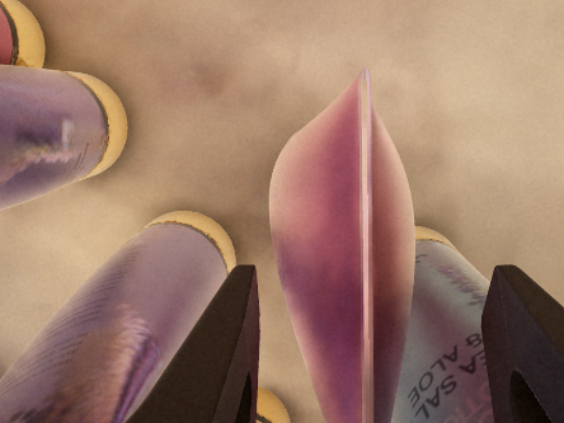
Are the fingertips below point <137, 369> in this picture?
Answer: No.
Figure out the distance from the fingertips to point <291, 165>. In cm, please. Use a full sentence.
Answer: Right now, point <291, 165> is 4.4 cm from the gripper tips.
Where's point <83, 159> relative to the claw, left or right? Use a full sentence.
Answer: Relative to the end effector, point <83, 159> falls on the left.
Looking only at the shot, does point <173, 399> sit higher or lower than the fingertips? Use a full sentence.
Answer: In the shot, point <173, 399> appears lower than the fingertips.
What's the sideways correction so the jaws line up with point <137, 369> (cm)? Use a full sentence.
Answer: Centering the tool tip on point <137, 369> calls for a sideways translation of 4.5 cm left.
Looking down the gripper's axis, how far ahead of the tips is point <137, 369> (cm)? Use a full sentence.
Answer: The approach-axis offset between the TCP and point <137, 369> is 1.1 cm.
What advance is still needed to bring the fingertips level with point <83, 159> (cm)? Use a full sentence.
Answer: The gripper's remaining advance to be level with point <83, 159> is 12.0 cm.
